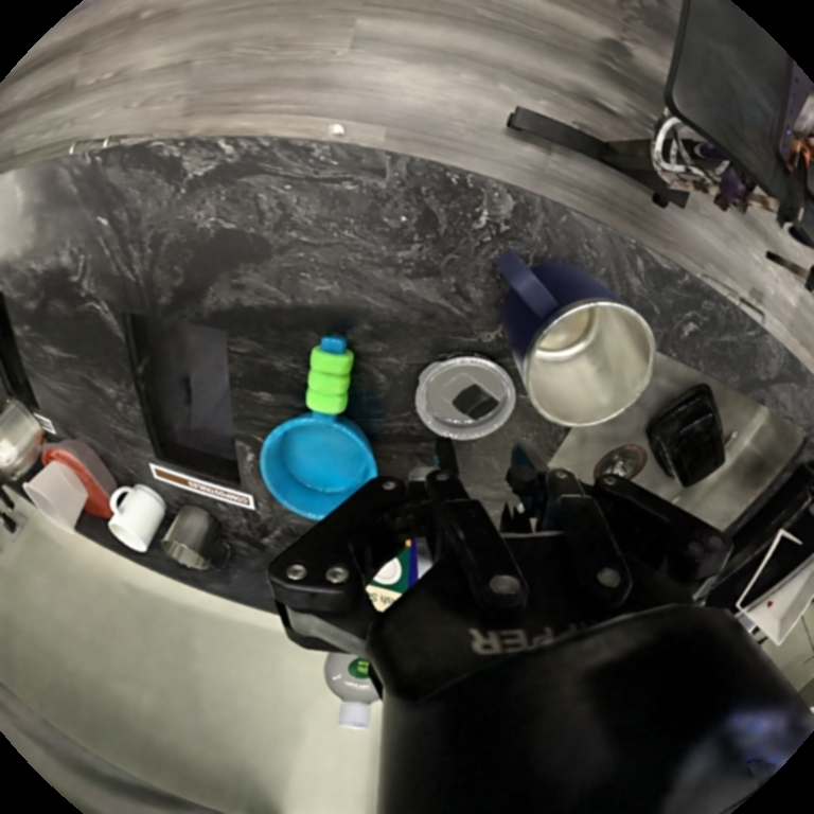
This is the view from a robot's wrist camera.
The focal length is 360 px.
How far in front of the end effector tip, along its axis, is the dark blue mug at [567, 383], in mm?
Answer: 100 mm
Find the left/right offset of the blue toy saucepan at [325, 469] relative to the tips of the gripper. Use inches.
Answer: left: 4.9 in
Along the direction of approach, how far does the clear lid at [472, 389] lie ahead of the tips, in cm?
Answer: 15.6 cm
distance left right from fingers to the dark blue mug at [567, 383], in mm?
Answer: right: 88 mm
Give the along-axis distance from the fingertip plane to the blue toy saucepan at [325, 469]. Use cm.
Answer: 18.4 cm
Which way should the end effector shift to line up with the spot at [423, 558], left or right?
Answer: left
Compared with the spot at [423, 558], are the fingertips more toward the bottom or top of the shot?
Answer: top
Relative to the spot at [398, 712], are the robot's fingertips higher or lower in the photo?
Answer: higher
